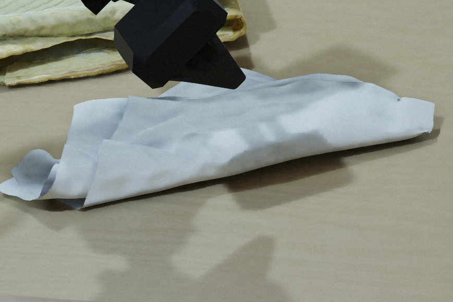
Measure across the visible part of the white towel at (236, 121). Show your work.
Physical span: about 25.2 cm
Edge pixels: (10, 170), (387, 90)
Span in the image = sqrt((387 - 10)^2 + (170 - 90)^2) = 385 px
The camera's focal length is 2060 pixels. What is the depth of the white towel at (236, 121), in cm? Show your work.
Depth = focal length * physical span / span in the image = 2060 * 25.2 / 385 = 134.8 cm
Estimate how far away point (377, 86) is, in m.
1.359
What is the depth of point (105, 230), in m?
1.256
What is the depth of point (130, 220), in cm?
126.5
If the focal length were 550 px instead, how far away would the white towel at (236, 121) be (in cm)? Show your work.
Depth = focal length * physical span / span in the image = 550 * 25.2 / 385 = 36.0 cm
